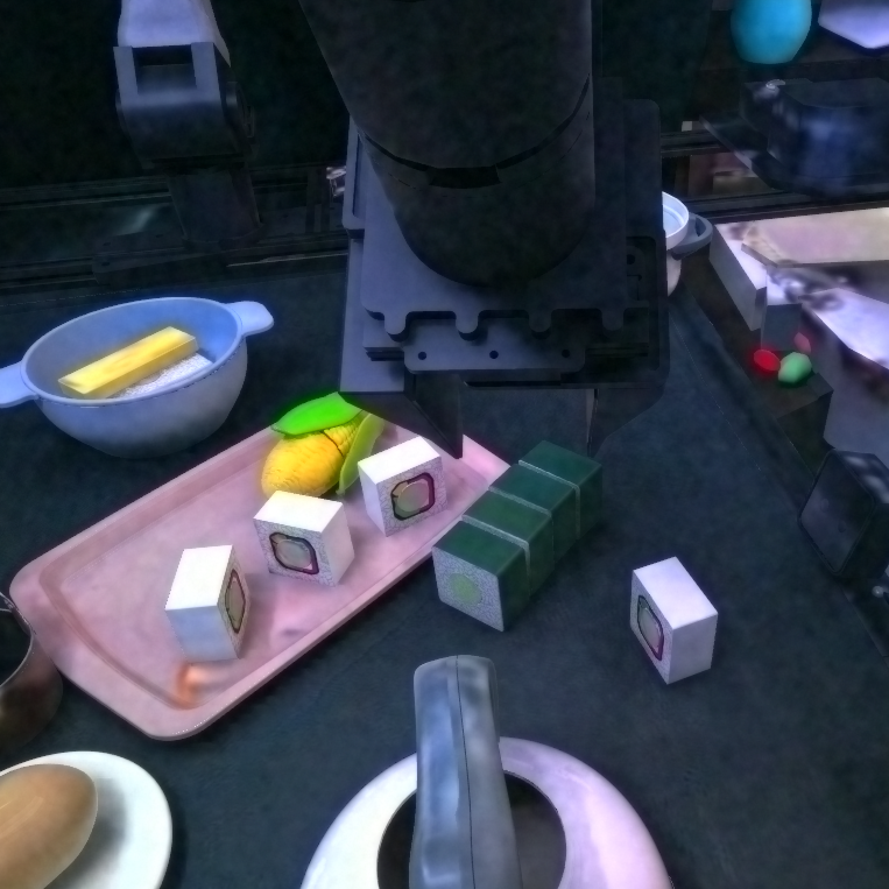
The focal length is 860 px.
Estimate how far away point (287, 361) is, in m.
0.586
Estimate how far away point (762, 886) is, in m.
0.305
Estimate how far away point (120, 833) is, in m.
0.319
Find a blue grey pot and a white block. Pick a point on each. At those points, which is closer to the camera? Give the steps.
Blue grey pot: pixel (230, 325), depth ~ 53.7 cm
White block: pixel (322, 529), depth ~ 39.6 cm
Compare the depths: 39.6 < 53.7
Closer to the camera: white block
